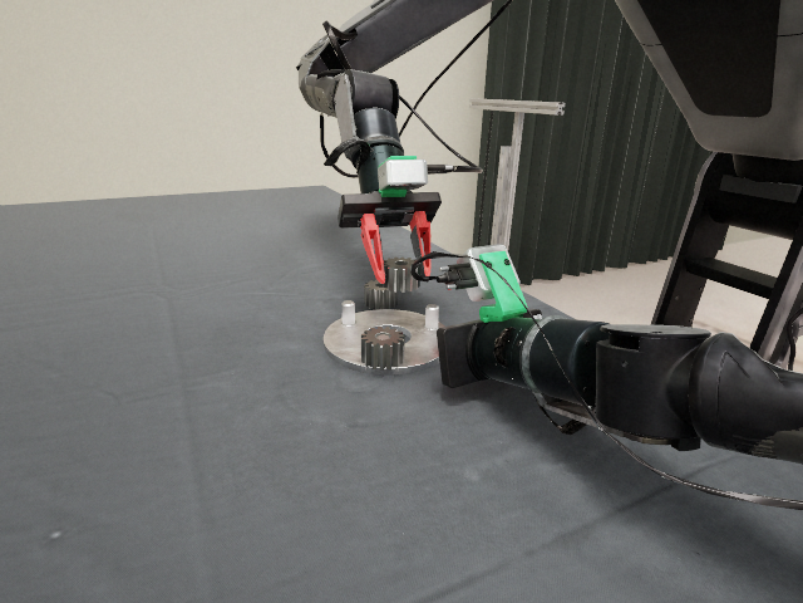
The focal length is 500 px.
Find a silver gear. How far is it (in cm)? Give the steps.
Location: (392, 347)
Edge pixels: (361, 348), (405, 348)
Size in pixels = 405 - 361 = 44 px
Physical size ≈ 4.2 cm
Depth = focal length · physical size / size in pixels = 500 · 4.2 / 44 = 47.7 cm
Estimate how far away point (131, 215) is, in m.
1.03
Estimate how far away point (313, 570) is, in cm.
28.3
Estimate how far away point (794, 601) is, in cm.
27.2
